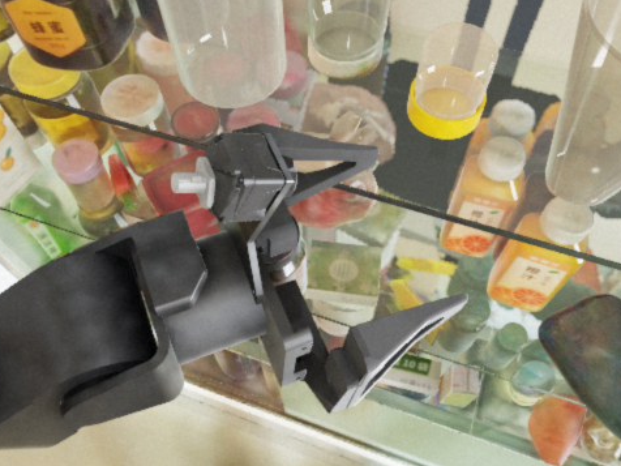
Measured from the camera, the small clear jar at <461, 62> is 36.5 cm away.
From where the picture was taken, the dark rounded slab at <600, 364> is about 56.8 cm away.
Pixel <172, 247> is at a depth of 26.7 cm.
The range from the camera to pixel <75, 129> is 67.4 cm.
